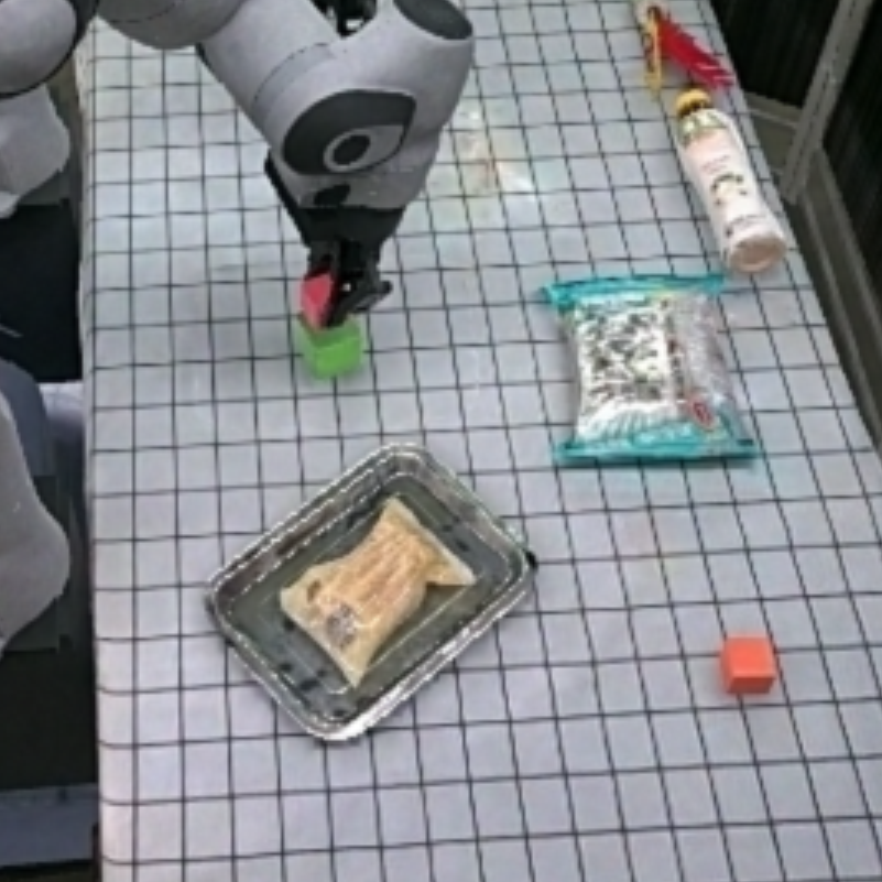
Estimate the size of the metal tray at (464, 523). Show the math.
Actual size ≈ 25.5 cm
Edges: (258, 680), (475, 494)
Size in the image = √((475 - 258)² + (680 - 494)²) = 286 px
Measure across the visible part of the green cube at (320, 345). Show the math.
Actual size ≈ 6.2 cm
Edges: (298, 345), (363, 345)
Size in the image = 363 - 298 = 65 px
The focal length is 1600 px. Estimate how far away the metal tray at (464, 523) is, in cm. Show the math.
Depth = focal length × actual size / size in the image = 1600 × 25.5 / 286 = 142.7 cm
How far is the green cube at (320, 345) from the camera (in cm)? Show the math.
Depth = focal length × actual size / size in the image = 1600 × 6.2 / 65 = 152.6 cm
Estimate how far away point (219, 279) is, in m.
1.593
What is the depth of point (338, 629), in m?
1.325
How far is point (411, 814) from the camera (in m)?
1.256
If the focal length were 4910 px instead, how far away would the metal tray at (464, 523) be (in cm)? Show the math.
Depth = focal length × actual size / size in the image = 4910 × 25.5 / 286 = 437.8 cm
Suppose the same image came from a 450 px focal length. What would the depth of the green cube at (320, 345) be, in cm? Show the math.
Depth = focal length × actual size / size in the image = 450 × 6.2 / 65 = 42.9 cm
